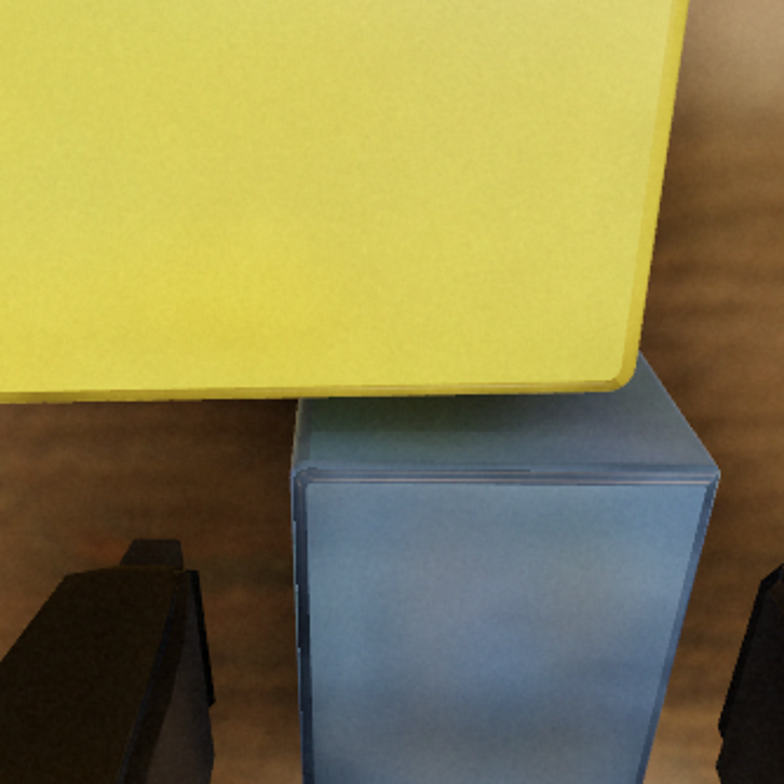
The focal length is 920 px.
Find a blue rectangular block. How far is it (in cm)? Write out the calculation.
Location: (435, 747)
Opposite edges: (298, 664), (673, 664)
Size in pixels = 673 - 298 = 375 px
Real size ~ 2.9 cm
Distance = focal length * real size / size in pixels = 920 * 2.9 / 375 = 7.1 cm
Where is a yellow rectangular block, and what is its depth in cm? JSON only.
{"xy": [411, 210], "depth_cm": 5.4}
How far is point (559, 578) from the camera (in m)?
0.07
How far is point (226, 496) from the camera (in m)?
0.10
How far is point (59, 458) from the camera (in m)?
0.10
